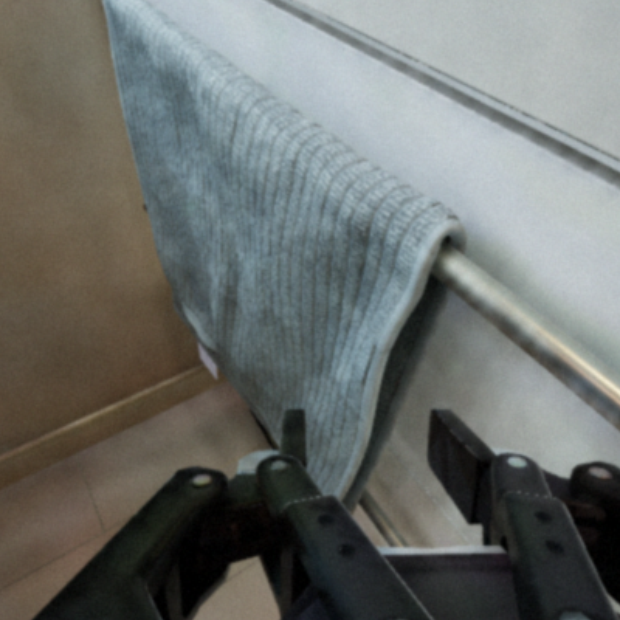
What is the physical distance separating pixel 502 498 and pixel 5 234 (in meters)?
0.689

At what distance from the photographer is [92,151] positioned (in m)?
0.607

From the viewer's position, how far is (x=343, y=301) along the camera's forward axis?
0.753ft

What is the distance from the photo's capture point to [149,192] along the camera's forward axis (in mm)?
483

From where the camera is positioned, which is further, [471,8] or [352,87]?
[352,87]

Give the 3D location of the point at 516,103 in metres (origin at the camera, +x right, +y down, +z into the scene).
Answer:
(0.067, -0.066, 0.152)

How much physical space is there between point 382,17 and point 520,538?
0.622ft

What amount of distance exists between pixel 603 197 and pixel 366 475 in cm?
22.6

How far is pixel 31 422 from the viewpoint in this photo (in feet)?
2.694

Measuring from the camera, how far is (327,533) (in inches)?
3.11

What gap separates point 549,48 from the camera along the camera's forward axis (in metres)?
0.138

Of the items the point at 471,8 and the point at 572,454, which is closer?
the point at 471,8

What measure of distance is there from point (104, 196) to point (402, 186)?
57.7 cm

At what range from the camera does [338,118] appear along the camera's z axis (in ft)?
0.783

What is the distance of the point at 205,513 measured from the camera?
0.317 feet

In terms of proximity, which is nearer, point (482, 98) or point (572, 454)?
point (482, 98)

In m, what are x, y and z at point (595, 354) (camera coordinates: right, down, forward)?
(0.102, 0.017, 0.161)
